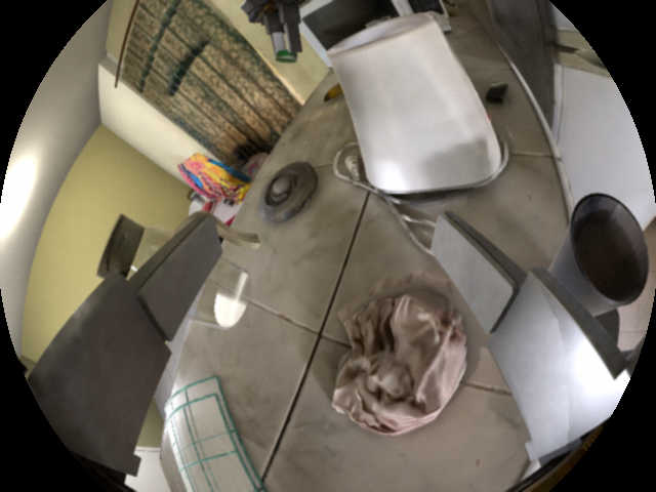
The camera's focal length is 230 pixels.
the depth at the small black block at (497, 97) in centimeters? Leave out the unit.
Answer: 22.5
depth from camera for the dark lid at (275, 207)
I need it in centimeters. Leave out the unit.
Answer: 38.0
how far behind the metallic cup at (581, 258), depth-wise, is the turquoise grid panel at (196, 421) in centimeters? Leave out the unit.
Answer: 13.7
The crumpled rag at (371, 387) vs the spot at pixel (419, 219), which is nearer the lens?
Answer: crumpled rag at (371, 387)
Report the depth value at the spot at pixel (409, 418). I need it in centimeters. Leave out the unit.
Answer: 13.3
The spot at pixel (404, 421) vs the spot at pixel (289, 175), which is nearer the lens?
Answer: spot at pixel (404, 421)
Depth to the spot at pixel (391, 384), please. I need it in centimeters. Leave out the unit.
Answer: 14.9
